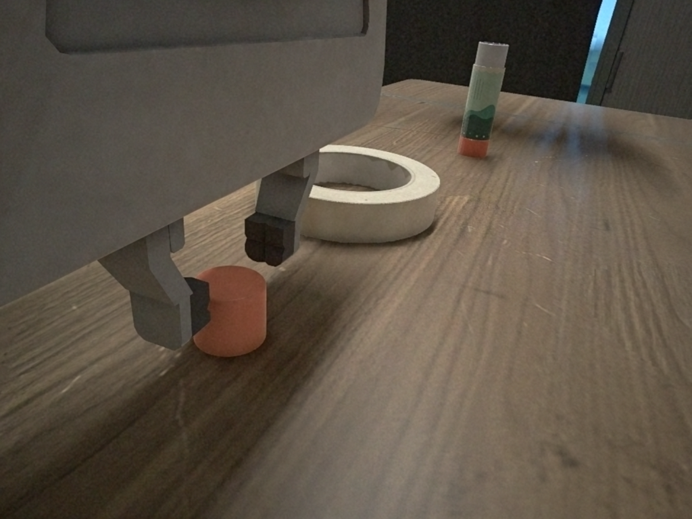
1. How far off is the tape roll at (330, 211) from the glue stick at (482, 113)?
236 mm.
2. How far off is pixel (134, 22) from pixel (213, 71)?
23 mm.
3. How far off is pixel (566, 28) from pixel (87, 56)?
1991 mm.
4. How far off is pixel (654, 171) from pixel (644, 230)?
178 mm.
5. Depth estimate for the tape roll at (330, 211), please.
264 mm.
